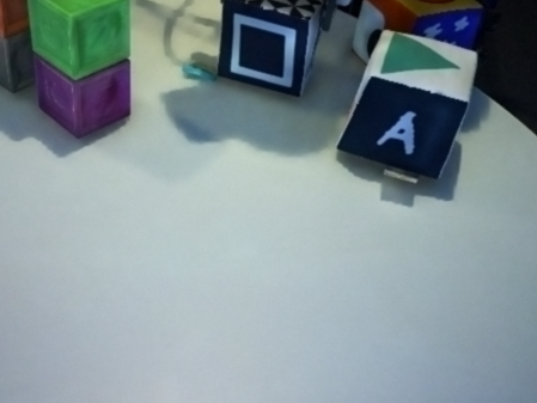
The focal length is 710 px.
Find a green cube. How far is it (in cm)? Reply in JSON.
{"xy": [95, 41], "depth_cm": 51.8}
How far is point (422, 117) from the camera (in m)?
0.519
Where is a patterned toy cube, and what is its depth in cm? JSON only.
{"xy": [404, 129], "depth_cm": 53.0}
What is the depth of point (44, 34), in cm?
52.4
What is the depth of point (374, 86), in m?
0.518
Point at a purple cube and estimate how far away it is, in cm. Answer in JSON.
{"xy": [72, 113], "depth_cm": 54.7}
